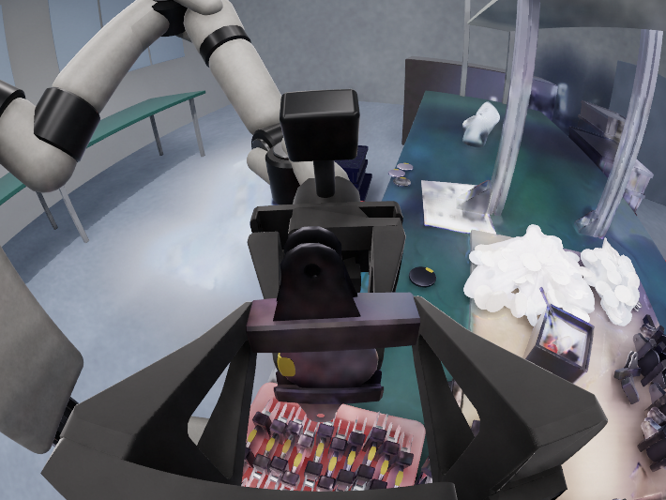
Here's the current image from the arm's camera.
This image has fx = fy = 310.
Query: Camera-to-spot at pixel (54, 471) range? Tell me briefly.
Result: About 0.029 m from the camera.
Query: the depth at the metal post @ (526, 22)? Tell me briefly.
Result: It's about 0.425 m away.
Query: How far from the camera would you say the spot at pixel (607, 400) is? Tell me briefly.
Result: It's 0.308 m away.
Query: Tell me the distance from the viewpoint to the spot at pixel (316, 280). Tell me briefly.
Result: Around 0.092 m.
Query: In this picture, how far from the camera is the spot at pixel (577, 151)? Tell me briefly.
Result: 1.182 m, roughly.
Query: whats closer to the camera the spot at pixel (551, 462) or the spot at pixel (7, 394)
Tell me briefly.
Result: The spot at pixel (551, 462), by the look of it.
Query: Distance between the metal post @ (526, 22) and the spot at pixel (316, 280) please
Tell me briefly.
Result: Around 0.700 m.
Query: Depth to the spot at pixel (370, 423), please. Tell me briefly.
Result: It's roughly 0.327 m from the lens.
